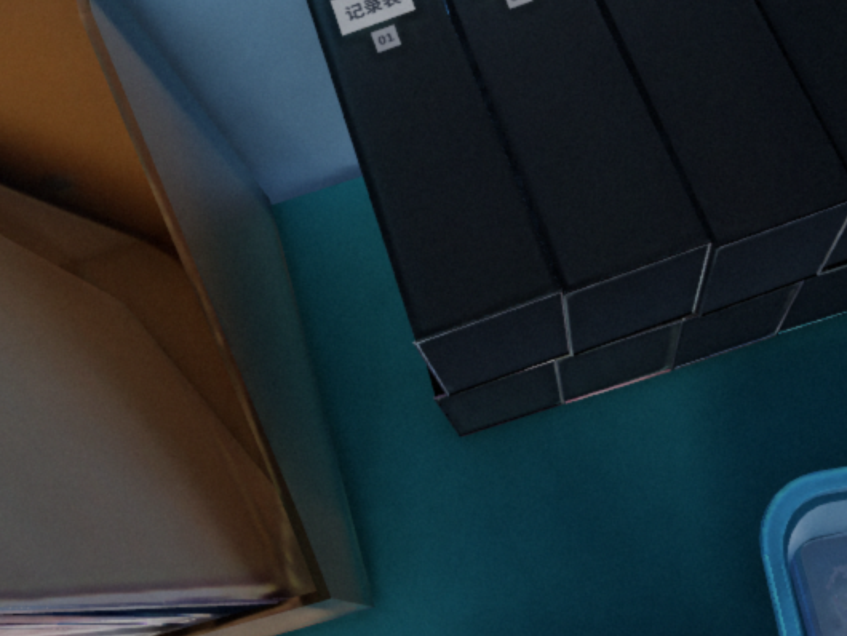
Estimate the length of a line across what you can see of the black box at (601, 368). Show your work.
Physical size ≈ 6.5 cm
Edges: (559, 382), (678, 343)
Apparent size = √((678 − 559)² + (382 − 343)²) = 125 px
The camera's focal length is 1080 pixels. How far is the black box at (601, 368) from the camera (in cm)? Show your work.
Distance = focal length × physical size / apparent size = 1080 × 6.5 / 125 = 56.2 cm
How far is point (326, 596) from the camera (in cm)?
48.9
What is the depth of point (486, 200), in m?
0.447
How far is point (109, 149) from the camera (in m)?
0.570
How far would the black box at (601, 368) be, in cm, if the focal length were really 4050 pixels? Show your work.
Distance = focal length × physical size / apparent size = 4050 × 6.5 / 125 = 210.6 cm
